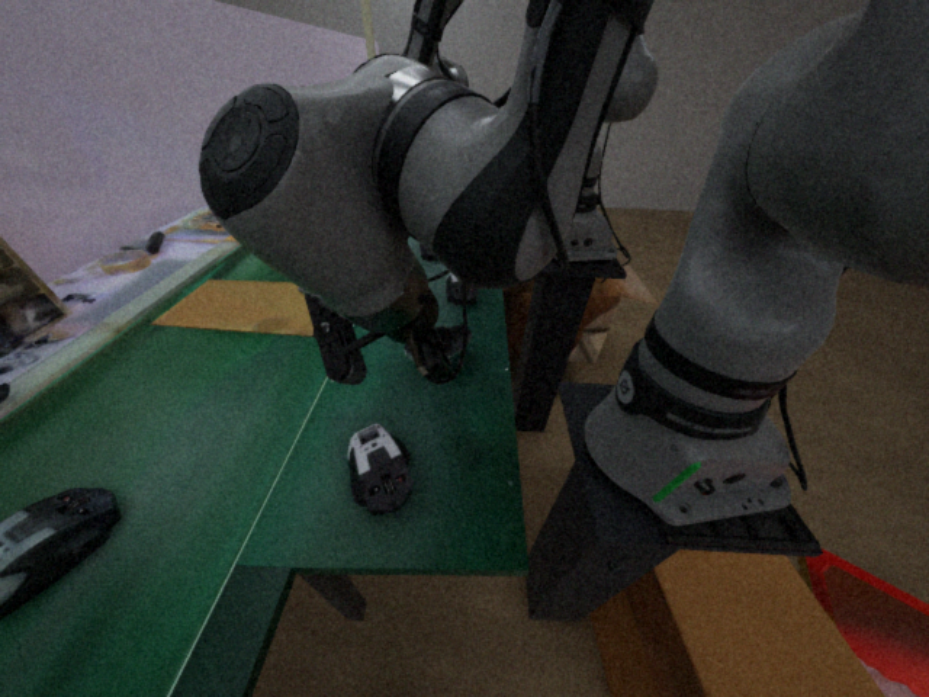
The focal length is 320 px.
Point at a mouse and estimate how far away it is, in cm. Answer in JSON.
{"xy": [32, 540], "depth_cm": 28.9}
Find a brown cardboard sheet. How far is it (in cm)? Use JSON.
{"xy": [218, 310], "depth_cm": 63.0}
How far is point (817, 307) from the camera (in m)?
0.227
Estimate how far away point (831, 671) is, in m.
0.510
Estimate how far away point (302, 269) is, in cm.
19.4
